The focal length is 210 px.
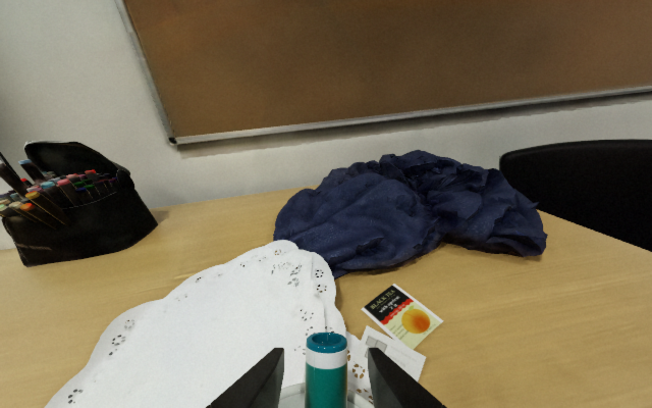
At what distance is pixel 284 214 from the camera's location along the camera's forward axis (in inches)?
17.26

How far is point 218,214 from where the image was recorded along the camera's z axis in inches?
21.12

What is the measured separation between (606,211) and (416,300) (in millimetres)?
691

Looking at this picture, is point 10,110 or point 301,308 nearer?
point 301,308

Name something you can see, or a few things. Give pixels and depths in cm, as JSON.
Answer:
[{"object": "marker", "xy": [320, 366], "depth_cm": 8.5}, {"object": "navy cloth", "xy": [401, 208], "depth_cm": 34.3}, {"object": "doily", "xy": [334, 317], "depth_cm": 21.1}, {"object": "tea packet", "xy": [397, 321], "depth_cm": 21.7}]

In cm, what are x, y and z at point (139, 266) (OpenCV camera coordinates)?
(-32.7, 10.9, 35.9)

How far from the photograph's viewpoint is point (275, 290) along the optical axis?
0.261 meters

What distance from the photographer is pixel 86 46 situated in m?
0.509

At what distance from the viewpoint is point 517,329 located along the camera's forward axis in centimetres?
20.0

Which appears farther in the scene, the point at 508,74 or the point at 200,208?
the point at 508,74

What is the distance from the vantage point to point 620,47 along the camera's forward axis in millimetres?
690

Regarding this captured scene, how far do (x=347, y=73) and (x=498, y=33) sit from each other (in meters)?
0.476

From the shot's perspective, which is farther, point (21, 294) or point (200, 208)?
point (200, 208)

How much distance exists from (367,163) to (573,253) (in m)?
0.400

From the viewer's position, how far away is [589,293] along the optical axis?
0.228 metres

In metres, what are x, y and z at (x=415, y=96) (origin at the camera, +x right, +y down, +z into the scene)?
(0.283, -0.341, 0.652)

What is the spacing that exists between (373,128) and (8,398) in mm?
796

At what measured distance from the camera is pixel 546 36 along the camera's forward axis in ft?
2.107
